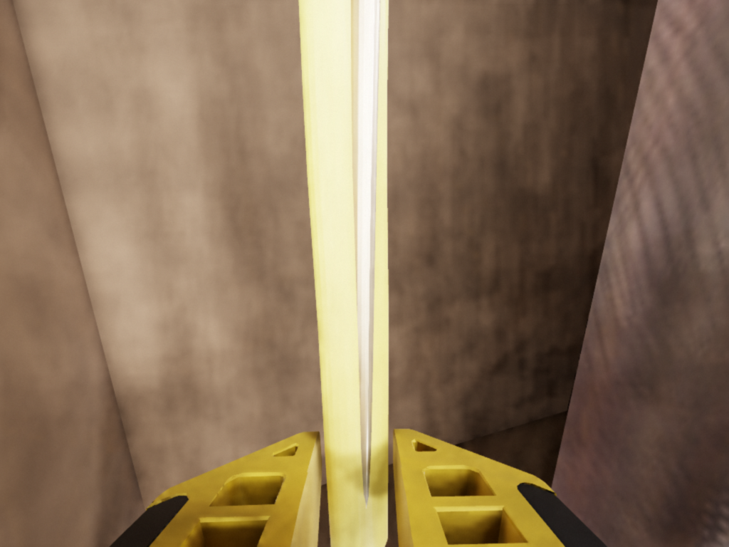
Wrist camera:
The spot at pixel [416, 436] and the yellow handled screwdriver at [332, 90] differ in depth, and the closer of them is the yellow handled screwdriver at [332, 90].
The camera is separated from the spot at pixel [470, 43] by 21 cm.
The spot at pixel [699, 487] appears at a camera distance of 8 cm.
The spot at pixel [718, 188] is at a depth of 7 cm.
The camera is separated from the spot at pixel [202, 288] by 19 cm.
